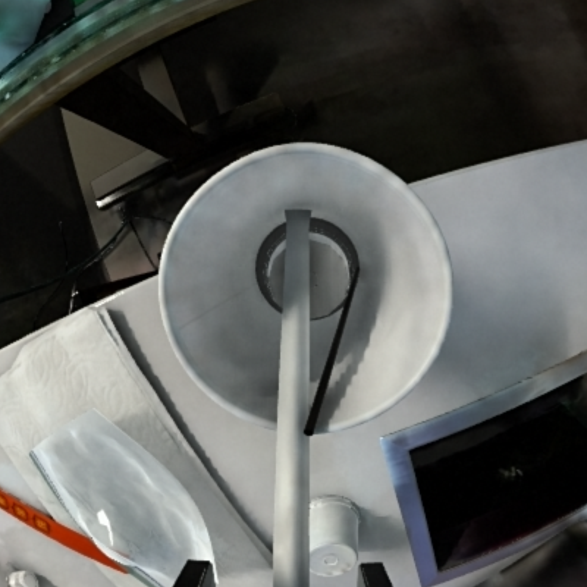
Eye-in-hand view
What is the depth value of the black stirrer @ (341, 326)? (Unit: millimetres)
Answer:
roughly 160 millimetres
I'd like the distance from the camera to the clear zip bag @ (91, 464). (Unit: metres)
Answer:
roughly 0.239 metres
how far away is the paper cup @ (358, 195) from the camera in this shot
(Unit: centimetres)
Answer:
roughly 13.5 centimetres
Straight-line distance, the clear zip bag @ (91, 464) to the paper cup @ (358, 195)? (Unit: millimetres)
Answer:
roughly 260 millimetres
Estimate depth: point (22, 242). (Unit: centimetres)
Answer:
roughly 110.4 centimetres
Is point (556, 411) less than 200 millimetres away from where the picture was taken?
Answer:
no
